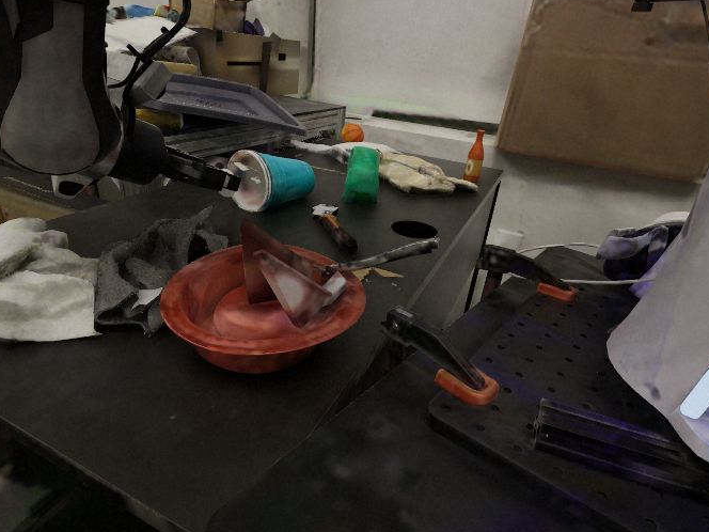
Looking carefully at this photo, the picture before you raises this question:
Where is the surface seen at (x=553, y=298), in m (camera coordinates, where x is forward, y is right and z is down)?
(0.476, 0.214, 0.035)

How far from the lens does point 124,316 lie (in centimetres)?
41.1

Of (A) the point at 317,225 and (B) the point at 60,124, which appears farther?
(A) the point at 317,225

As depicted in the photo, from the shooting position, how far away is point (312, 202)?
0.76m

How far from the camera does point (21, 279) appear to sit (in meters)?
0.39

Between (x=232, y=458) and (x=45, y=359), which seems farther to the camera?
(x=45, y=359)

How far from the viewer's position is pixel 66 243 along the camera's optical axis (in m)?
0.46

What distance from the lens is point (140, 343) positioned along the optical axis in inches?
15.21

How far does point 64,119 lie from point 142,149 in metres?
0.19

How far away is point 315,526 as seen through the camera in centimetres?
23.7

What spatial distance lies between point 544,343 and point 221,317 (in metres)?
0.29

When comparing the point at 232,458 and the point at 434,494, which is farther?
the point at 232,458

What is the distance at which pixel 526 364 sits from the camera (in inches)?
14.38

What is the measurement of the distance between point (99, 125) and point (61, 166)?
46 millimetres

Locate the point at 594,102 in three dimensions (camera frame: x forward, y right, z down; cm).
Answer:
(118.2, 63.1, -43.1)

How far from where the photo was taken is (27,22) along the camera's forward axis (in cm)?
27.3

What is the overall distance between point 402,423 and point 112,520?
3.213ft
